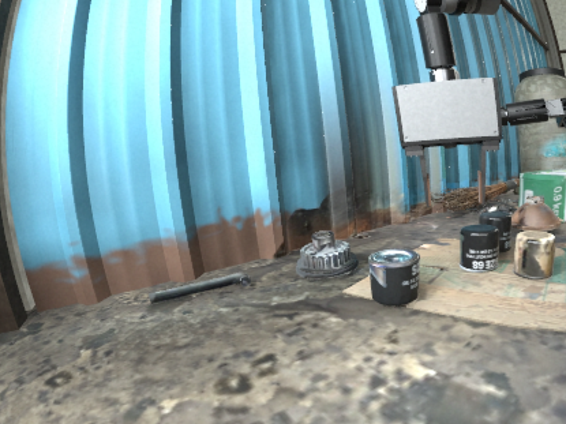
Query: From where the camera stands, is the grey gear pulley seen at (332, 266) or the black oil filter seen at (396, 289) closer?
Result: The black oil filter
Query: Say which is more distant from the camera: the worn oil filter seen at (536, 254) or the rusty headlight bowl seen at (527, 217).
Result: The rusty headlight bowl
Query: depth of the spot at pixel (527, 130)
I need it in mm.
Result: 1093 mm
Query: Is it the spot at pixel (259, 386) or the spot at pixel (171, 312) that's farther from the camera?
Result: The spot at pixel (171, 312)
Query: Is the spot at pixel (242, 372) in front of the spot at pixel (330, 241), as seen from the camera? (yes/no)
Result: Yes
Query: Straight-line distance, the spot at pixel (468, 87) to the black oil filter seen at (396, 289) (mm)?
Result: 273 mm
